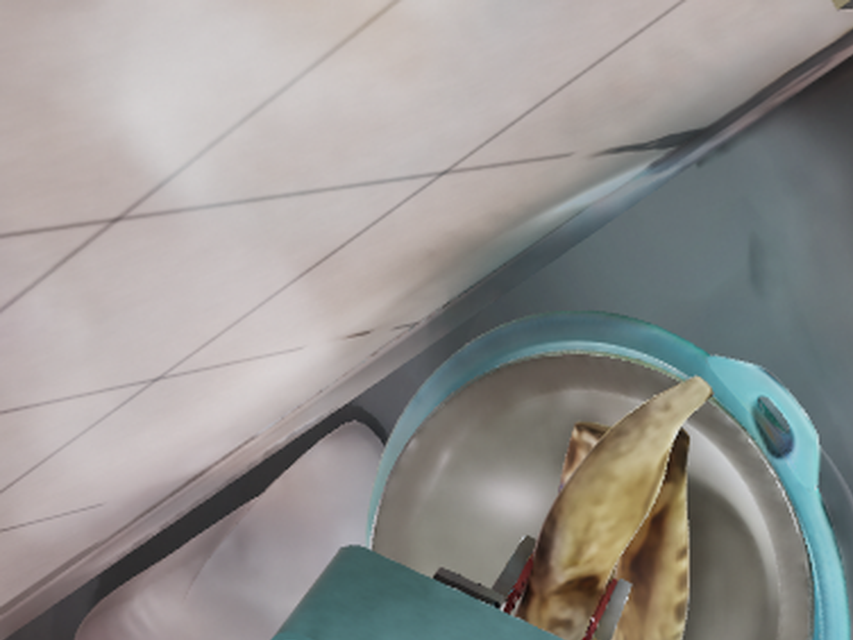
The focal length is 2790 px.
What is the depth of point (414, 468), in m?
1.099
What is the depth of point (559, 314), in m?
1.053
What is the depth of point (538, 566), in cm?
102.4
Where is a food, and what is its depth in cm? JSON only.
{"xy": [568, 552], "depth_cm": 101.9}
